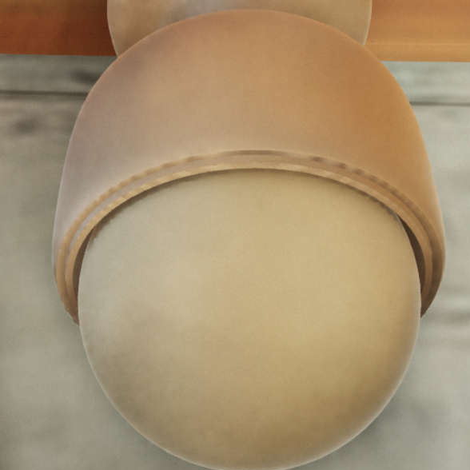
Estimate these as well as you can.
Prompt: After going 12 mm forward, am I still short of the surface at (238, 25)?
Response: Yes

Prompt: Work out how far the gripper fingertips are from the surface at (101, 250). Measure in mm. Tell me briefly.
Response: My estimate: 23 mm.

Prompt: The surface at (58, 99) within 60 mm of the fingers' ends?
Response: No

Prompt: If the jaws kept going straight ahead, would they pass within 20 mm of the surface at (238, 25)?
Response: No

